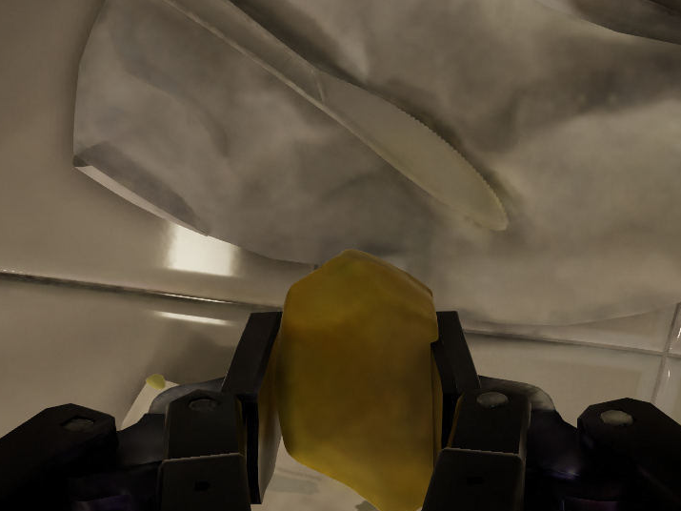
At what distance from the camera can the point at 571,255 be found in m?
0.300

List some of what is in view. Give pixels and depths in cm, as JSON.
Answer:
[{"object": "plastic knife", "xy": [387, 138], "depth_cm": 28.4}, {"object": "yellow chunk", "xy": [335, 386], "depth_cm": 18.5}]

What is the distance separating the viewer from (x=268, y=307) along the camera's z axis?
1.021 feet

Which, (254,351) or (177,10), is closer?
(254,351)

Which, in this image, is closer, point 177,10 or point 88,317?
point 177,10

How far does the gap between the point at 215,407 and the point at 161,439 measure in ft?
0.033

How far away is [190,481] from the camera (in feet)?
0.450

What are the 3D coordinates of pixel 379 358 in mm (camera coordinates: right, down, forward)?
(7, 18, 186)

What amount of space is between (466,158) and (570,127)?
0.098ft

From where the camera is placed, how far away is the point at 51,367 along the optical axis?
31.4cm

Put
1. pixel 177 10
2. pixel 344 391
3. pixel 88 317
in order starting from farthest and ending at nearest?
1. pixel 88 317
2. pixel 177 10
3. pixel 344 391

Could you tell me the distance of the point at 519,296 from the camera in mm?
303

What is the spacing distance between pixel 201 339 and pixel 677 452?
0.188m

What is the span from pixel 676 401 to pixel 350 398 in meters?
0.173

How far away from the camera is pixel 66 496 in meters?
0.159

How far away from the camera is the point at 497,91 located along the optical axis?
28.1cm

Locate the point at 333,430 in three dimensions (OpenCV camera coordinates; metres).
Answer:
(-0.001, 0.031, 0.187)

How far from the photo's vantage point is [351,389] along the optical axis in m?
0.186
